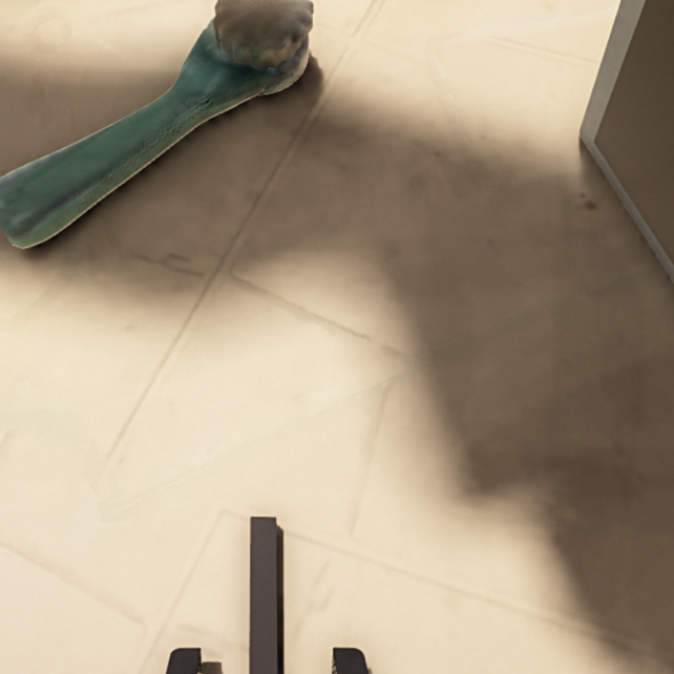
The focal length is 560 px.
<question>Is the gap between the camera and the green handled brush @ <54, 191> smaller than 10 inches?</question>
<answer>yes</answer>
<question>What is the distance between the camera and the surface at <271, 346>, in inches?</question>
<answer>7.4 inches</answer>
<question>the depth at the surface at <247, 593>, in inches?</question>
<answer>6.1 inches</answer>
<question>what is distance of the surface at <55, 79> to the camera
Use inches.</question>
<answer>8.9 inches</answer>
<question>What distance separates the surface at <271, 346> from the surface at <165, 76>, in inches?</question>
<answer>4.9 inches</answer>
